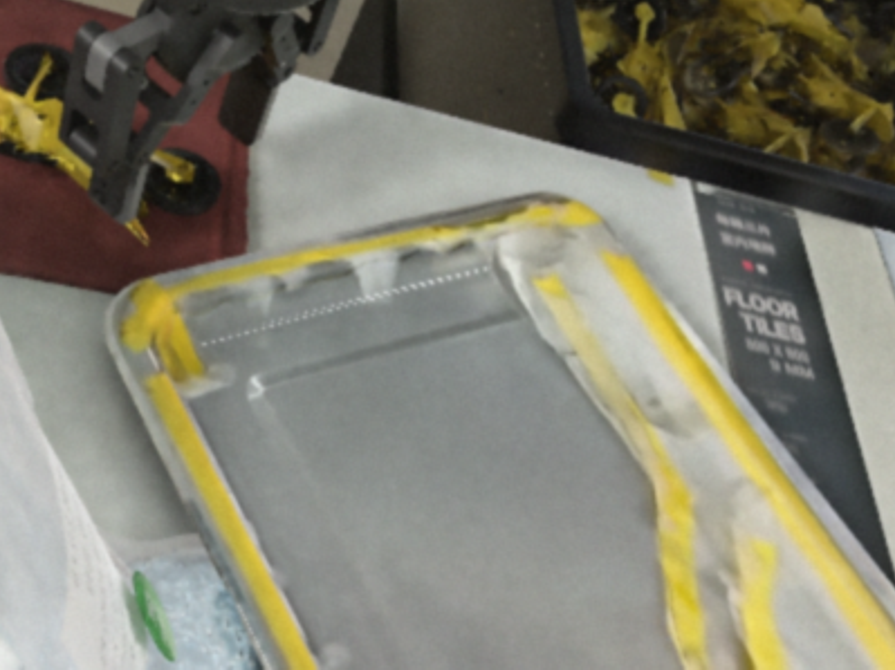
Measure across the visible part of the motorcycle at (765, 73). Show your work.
Real size ~ 14.3 cm
Opposite edges: (695, 32), (879, 140)
Size in pixels = sqrt((879 - 695)**2 + (140 - 32)**2) = 213 px
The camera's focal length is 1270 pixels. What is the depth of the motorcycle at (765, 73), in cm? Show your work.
Distance from the camera = focal length * real size / size in pixels = 1270 * 14.3 / 213 = 85.3 cm
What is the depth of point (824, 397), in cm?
61.1
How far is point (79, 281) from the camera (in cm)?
53.1
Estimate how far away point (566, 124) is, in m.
0.686
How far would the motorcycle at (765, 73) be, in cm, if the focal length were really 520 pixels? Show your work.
Distance from the camera = focal length * real size / size in pixels = 520 * 14.3 / 213 = 34.9 cm
